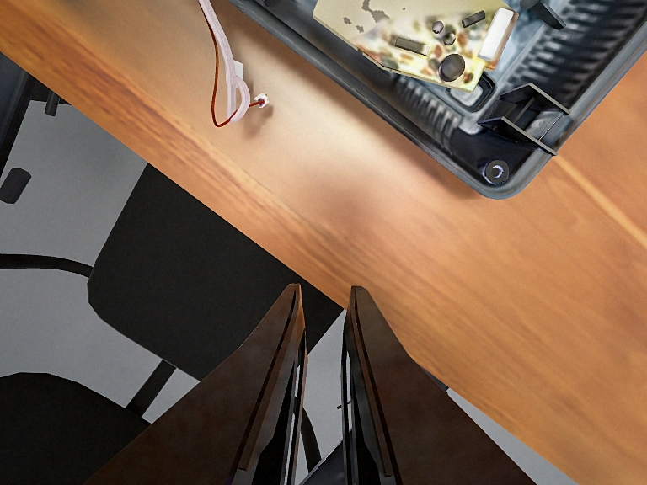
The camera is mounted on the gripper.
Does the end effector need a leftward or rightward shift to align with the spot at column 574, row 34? right
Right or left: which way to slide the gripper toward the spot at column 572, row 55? right
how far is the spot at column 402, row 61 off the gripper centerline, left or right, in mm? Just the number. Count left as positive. -41
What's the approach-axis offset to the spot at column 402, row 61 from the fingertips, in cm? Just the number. 15.3
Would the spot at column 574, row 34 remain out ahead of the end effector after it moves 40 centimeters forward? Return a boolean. false
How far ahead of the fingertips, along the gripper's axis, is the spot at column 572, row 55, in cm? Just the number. 14.7
